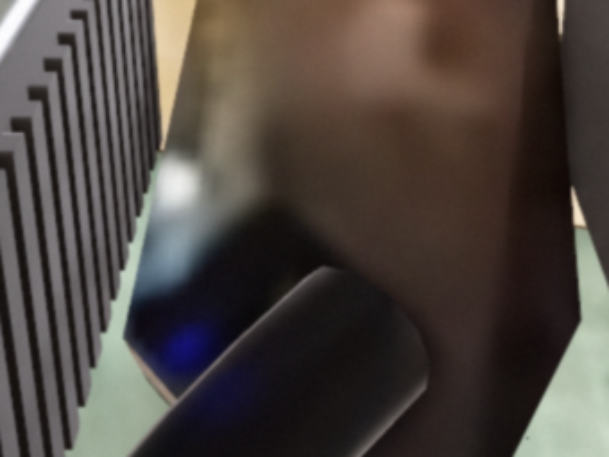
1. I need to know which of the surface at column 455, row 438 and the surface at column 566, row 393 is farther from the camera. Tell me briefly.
The surface at column 566, row 393, I'd say.
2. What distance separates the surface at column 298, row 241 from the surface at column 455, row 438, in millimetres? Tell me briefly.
Close to 19 millimeters.
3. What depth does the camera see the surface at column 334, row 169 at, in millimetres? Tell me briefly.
Around 102 millimeters.
